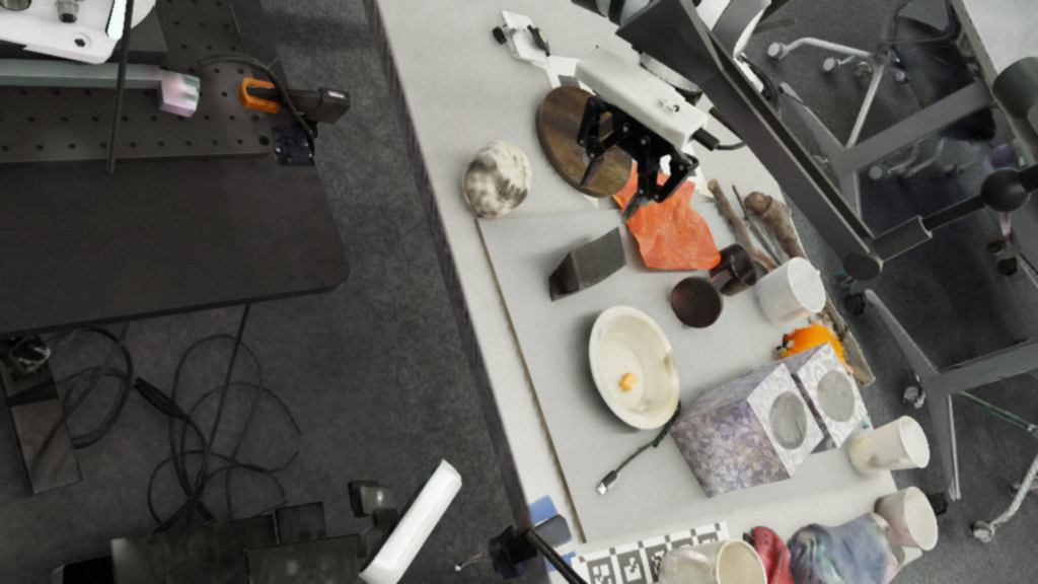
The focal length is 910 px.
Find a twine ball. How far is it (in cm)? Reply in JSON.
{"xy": [486, 189], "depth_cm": 106.2}
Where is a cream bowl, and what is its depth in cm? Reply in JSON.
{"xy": [642, 349], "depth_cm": 117.5}
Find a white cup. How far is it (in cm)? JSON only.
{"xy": [791, 293], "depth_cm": 134.3}
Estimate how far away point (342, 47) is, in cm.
207.9
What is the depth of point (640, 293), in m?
1.233
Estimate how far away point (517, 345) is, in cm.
106.2
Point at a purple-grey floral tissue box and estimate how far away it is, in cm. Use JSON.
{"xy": [757, 413], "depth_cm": 108.1}
